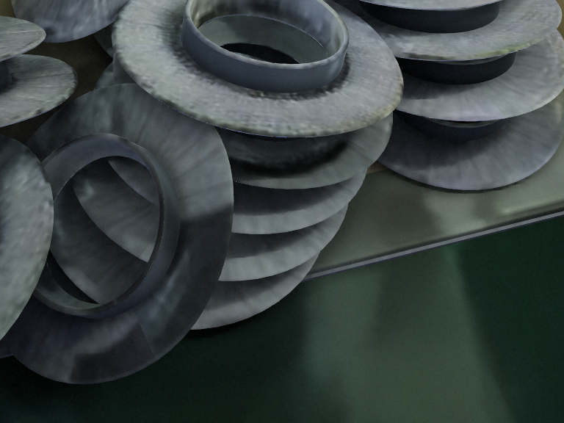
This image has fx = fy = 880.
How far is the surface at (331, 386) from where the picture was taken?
371 mm
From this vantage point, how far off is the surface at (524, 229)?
423 mm
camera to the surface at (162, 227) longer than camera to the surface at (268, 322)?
no
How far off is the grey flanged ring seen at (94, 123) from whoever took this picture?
365 mm
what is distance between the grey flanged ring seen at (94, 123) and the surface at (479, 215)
184 mm
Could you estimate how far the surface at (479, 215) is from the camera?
418 mm
